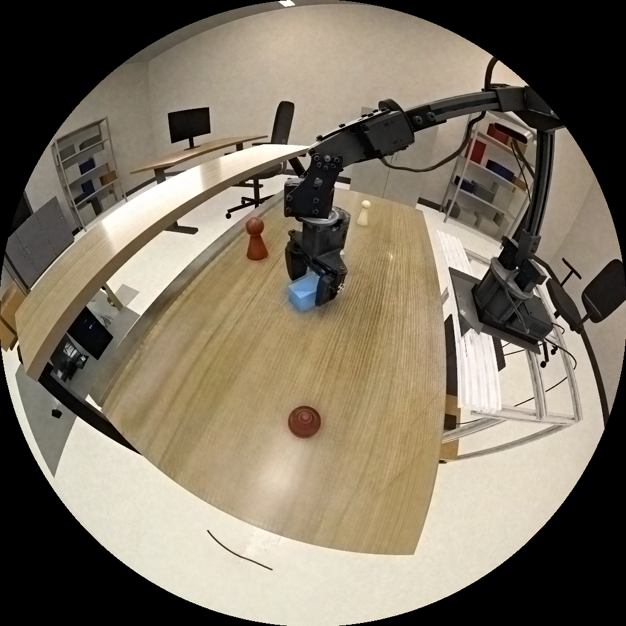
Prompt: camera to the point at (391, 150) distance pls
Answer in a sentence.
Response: The image puts the point at (391, 150) at a depth of 12.5 cm.

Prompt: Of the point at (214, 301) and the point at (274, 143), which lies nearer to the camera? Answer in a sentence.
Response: For the point at (214, 301) versus the point at (274, 143), closer to the camera is the point at (214, 301).

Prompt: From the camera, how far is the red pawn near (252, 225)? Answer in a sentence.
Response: The distance from the camera to the red pawn near (252, 225) is 30.7 cm.

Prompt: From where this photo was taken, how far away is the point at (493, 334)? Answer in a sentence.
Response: The point at (493, 334) sits 29.0 cm from the camera.

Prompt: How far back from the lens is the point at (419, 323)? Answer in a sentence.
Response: The distance from the camera to the point at (419, 323) is 29.2 cm.

